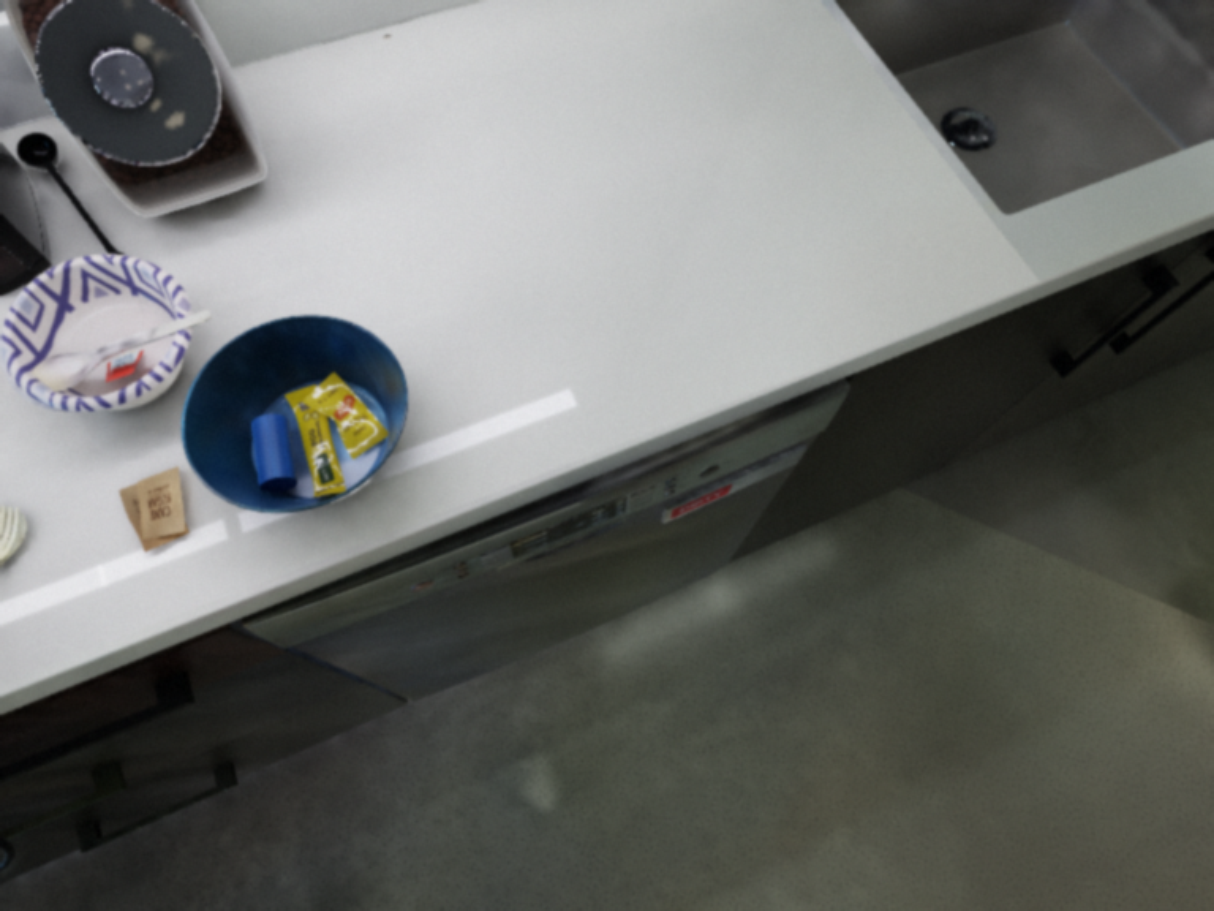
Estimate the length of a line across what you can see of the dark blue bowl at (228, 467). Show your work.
True size ≈ 17.4 cm
Edges: (182, 414), (406, 414)
Size in pixels = 406 - 182 = 224 px
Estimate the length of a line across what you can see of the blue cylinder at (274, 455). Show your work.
True size ≈ 6.6 cm
Edges: (269, 414), (279, 491)
Size in pixels = sqrt((279 - 269)^2 + (491 - 414)^2) = 78 px
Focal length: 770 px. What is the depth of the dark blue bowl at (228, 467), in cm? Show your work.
Distance = focal length * true size / size in pixels = 770 * 17.4 / 224 = 59.8 cm
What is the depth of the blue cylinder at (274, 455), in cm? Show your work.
Distance = focal length * true size / size in pixels = 770 * 6.6 / 78 = 65.2 cm
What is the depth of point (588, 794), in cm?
135.9
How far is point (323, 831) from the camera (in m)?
1.32
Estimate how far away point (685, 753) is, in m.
1.39
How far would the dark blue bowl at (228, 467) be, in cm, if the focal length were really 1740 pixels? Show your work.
Distance = focal length * true size / size in pixels = 1740 * 17.4 / 224 = 135.2 cm
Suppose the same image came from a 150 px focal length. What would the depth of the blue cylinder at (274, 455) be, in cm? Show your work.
Distance = focal length * true size / size in pixels = 150 * 6.6 / 78 = 12.7 cm
